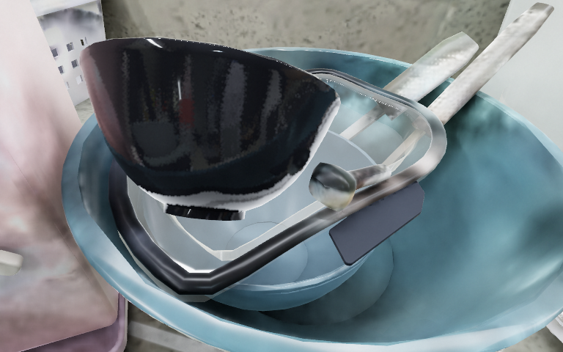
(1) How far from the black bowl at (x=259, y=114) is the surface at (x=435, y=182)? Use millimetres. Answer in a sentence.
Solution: The black bowl at (x=259, y=114) lies at a distance from the surface at (x=435, y=182) of about 190 millimeters.
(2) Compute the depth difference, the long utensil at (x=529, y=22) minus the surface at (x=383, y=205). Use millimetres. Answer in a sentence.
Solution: Measured from the camera, the long utensil at (x=529, y=22) sits behind the surface at (x=383, y=205) by 61 millimeters.
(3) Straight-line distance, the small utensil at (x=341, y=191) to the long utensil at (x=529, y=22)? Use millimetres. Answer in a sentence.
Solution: A straight line from the small utensil at (x=341, y=191) to the long utensil at (x=529, y=22) would be 194 millimeters long.
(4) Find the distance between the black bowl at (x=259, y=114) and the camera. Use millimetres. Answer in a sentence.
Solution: In camera coordinates, the black bowl at (x=259, y=114) has a depth of 105 millimeters.
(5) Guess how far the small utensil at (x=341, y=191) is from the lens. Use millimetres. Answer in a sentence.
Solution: As far as I can tell, the small utensil at (x=341, y=191) is 136 millimeters from the camera.
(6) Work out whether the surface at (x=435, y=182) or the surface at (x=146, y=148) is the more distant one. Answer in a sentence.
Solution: Of the surface at (x=435, y=182) and the surface at (x=146, y=148), the one sitting further away is the surface at (x=435, y=182).
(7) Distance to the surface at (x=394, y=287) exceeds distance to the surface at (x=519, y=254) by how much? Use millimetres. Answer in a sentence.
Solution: Relative to the surface at (x=519, y=254), the surface at (x=394, y=287) is further back by 61 millimeters.
